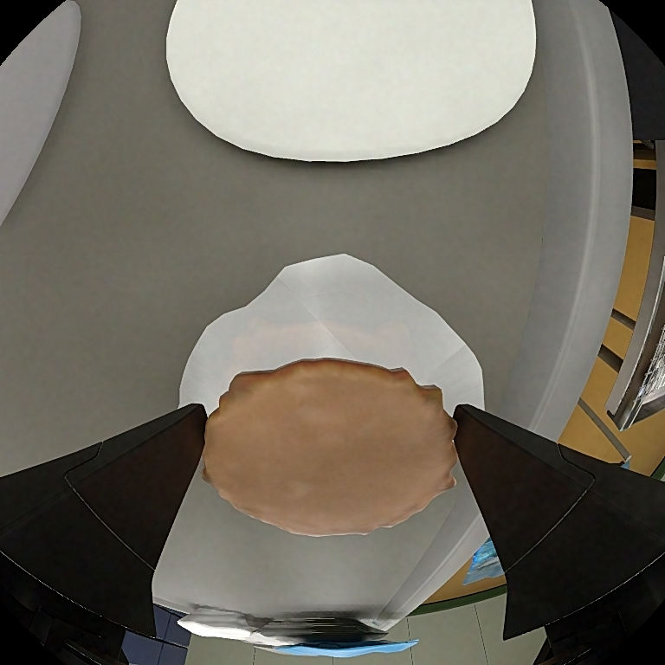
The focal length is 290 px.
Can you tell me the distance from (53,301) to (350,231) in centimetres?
14.7

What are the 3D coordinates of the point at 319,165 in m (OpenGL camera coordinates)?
(-0.004, 0.052, -0.082)

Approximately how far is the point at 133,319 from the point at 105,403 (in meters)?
0.065

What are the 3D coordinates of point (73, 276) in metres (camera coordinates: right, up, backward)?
(-0.117, 0.025, -0.095)

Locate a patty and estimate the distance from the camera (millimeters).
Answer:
[293,415], 76 millimeters

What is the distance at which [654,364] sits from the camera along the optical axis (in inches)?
10.02

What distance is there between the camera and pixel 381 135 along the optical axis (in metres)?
0.068

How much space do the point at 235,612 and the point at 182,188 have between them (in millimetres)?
676

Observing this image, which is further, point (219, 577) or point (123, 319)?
point (219, 577)

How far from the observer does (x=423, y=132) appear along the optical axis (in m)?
0.067

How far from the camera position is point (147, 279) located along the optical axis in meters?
0.097

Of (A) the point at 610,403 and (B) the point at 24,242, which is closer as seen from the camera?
(B) the point at 24,242

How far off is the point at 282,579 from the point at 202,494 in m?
0.175

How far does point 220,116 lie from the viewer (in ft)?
0.212

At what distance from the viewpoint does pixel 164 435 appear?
61mm

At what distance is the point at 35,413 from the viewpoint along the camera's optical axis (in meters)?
0.136

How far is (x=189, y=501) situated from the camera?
6.34 inches

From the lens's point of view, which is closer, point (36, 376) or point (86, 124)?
point (86, 124)
